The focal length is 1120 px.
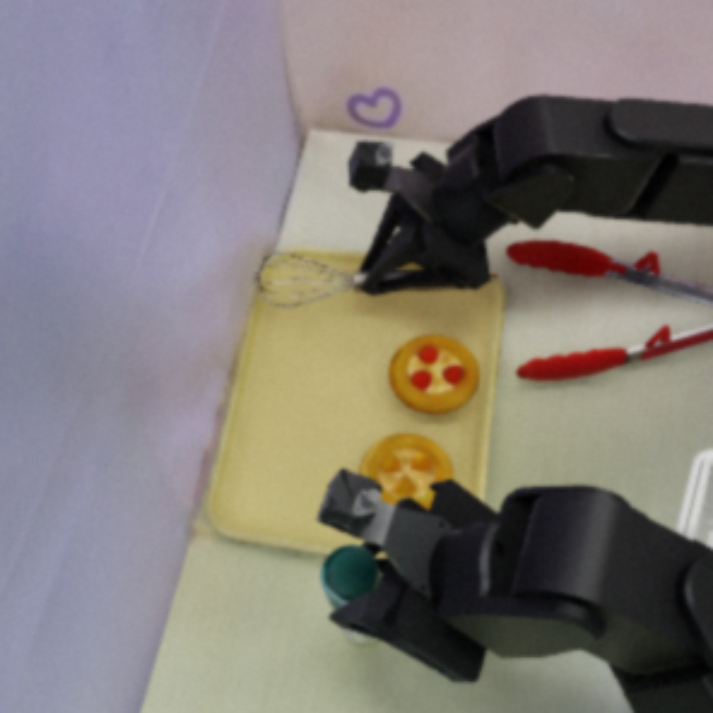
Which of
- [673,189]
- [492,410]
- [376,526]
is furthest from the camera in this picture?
[492,410]

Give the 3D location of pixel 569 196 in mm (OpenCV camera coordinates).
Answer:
(149, -111, 838)

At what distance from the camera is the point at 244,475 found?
903 mm

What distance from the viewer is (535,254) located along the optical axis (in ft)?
3.333

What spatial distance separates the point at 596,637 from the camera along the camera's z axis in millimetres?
552

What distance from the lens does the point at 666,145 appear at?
32.58 inches

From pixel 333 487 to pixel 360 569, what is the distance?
0.347ft

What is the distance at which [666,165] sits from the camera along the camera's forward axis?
85.0 centimetres

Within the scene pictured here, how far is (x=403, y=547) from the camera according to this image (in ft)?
2.000

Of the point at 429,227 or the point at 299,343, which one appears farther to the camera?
the point at 299,343

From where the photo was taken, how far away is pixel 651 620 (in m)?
0.551

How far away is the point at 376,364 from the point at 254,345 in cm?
10.7

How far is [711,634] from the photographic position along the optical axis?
548 millimetres

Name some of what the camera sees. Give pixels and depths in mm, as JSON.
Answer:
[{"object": "tart", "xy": [427, 384], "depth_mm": 920}]

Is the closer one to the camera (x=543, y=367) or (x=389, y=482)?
(x=389, y=482)

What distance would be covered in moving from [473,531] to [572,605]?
0.239ft

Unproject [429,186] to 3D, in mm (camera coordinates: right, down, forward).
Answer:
(54, -127, 888)

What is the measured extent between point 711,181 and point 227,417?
1.314 feet
